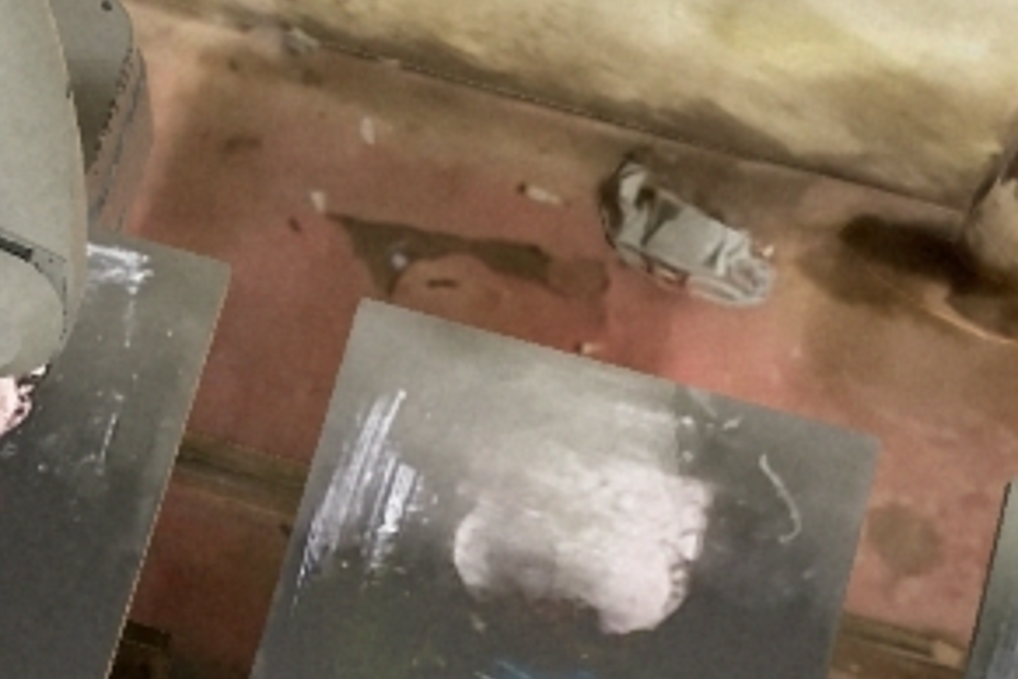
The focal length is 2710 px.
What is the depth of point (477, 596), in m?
1.999
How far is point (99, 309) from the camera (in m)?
2.060
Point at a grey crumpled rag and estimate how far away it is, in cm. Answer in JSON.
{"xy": [690, 232], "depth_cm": 301.1}
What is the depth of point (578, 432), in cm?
203.1
